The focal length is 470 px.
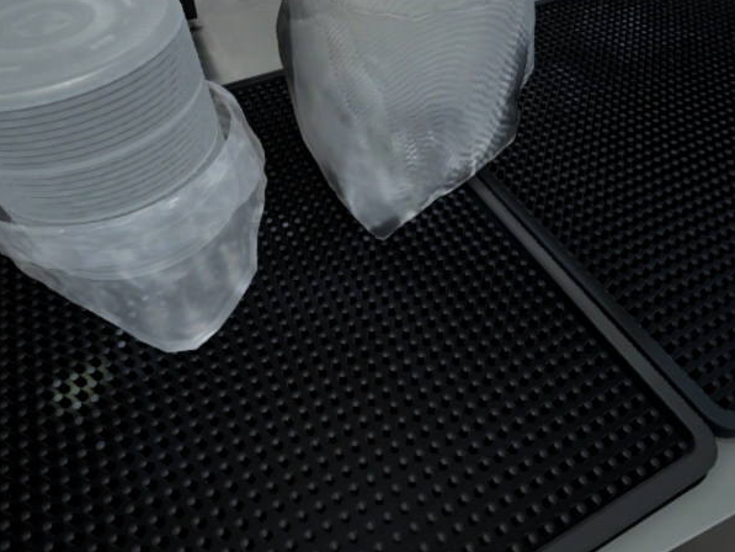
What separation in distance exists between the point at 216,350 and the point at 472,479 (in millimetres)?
111

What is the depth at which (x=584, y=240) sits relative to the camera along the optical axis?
220 mm

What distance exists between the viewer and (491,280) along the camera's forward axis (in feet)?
0.702

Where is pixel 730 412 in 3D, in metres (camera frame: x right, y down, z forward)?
(0.129, 0.048, 0.169)

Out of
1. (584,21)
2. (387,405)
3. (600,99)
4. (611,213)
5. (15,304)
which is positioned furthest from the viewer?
(584,21)

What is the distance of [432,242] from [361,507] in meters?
0.122

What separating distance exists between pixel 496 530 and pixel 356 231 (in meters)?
0.139

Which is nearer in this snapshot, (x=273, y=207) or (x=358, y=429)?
(x=358, y=429)

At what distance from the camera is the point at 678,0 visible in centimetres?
36.5

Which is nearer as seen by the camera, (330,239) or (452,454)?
(452,454)

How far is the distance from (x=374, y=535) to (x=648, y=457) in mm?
99

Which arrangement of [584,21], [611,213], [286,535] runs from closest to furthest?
[286,535], [611,213], [584,21]

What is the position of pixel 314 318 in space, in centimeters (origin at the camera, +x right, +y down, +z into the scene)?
(-2.3, 1.8, 20.2)

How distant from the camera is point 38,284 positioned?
214 millimetres

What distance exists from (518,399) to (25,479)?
0.175 meters

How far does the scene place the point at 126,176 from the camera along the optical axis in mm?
172

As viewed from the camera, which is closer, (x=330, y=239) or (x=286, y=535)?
(x=286, y=535)

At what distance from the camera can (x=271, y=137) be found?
28.0 cm

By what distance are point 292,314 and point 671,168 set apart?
0.693ft

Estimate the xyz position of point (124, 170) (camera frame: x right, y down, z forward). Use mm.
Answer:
(-87, -38, 170)

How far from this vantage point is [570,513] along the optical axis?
0.157 meters

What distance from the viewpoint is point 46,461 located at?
0.171 meters

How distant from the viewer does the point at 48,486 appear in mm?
161
